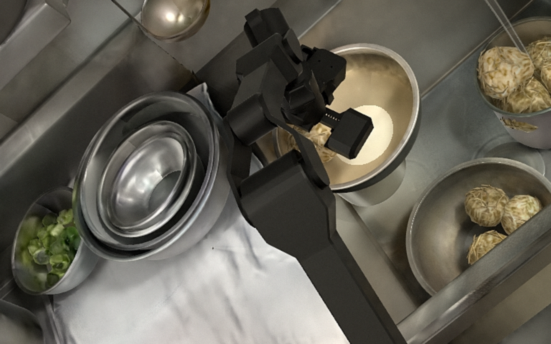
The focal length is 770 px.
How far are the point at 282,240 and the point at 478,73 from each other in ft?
1.963

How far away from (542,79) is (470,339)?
40.6cm

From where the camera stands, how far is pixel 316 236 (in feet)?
2.313

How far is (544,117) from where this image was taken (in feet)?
3.661

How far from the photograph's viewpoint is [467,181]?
1.217 metres

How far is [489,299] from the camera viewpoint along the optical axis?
0.867 metres

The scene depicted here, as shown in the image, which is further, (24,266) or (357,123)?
(24,266)

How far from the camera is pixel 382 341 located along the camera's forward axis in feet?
2.332

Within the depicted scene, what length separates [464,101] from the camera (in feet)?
4.346

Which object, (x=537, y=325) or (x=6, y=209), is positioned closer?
(x=6, y=209)

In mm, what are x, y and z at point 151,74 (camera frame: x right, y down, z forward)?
(-195, -153, 1209)

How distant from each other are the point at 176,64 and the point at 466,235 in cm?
53.3

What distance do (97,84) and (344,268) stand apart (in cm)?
62.2

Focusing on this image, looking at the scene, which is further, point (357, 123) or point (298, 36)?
point (298, 36)

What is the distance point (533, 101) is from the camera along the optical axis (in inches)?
44.20

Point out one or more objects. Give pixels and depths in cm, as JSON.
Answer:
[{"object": "steel bowl", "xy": [163, 228], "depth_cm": 107.6}, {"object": "metal ladle", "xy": [180, 24], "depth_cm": 109.8}]

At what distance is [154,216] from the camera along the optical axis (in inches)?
40.82

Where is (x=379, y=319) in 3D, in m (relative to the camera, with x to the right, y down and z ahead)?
(0.096, 0.136, 0.708)
